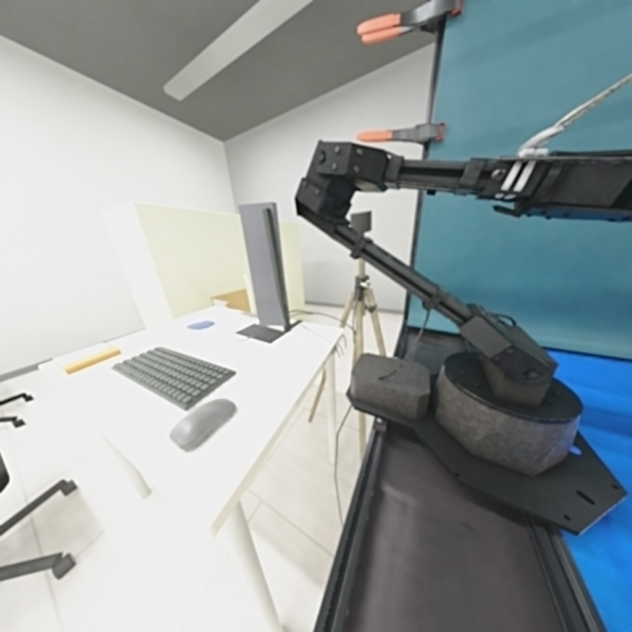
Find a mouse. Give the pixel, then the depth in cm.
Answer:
(210, 416), 33.7 cm

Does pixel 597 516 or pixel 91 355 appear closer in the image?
pixel 597 516

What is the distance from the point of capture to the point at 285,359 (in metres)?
0.547

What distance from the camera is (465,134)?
0.452 m

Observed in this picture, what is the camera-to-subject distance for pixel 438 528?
0.201 m

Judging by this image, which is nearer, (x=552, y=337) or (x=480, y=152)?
(x=480, y=152)

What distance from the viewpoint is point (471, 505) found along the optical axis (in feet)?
0.711

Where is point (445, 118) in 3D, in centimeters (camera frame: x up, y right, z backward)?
(48.4, 31.8, -45.8)

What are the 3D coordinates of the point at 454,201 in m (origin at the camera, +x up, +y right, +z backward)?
(0.306, 0.370, -0.500)

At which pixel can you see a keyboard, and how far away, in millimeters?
(200, 376), 469 millimeters

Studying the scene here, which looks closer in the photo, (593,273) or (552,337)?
(593,273)

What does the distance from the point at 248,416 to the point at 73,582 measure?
1.024 m

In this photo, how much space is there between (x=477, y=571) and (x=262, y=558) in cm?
86.0

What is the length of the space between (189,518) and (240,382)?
0.783 feet

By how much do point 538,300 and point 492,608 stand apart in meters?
0.610

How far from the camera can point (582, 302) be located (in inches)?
17.70

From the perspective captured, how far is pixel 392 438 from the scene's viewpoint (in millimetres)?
295

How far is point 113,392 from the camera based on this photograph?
1.483ft

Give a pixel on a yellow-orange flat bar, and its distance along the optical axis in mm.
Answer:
[69,368], 530 mm

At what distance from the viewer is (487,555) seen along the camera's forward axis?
0.598 ft
